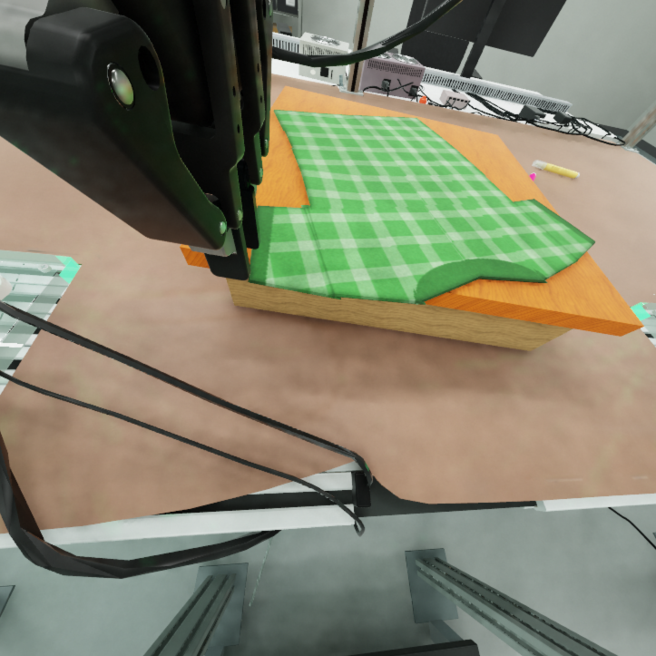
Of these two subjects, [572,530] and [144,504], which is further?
[572,530]

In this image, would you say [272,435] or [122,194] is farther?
[272,435]

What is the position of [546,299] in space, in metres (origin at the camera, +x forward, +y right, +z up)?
(0.231, 0.215, 0.027)

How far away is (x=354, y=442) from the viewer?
0.734ft

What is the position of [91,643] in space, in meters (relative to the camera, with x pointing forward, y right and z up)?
(0.579, -0.600, -0.801)

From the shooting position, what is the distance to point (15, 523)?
151 millimetres

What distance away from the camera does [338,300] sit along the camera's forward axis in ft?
0.885

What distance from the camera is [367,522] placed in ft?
2.589

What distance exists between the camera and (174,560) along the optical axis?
0.562ft

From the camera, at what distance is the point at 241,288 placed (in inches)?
10.48

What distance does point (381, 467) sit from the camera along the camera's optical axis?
21.3cm

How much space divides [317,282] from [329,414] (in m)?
0.135

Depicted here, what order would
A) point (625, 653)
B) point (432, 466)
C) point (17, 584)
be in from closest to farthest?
point (432, 466) → point (17, 584) → point (625, 653)

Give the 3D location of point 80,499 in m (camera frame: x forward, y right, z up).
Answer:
(0.181, -0.193, -0.134)

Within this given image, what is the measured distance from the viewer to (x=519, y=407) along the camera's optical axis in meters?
0.278

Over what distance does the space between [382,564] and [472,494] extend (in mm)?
792

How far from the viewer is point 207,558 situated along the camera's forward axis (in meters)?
0.179

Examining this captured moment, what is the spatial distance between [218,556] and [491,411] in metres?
0.303

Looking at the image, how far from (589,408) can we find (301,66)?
1.270m

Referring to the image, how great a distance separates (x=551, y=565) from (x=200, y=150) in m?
1.404

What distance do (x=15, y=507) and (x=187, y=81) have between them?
0.876ft

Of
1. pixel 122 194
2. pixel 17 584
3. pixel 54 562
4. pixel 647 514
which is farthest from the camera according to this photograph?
pixel 647 514

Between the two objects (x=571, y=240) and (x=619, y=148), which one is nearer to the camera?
(x=571, y=240)
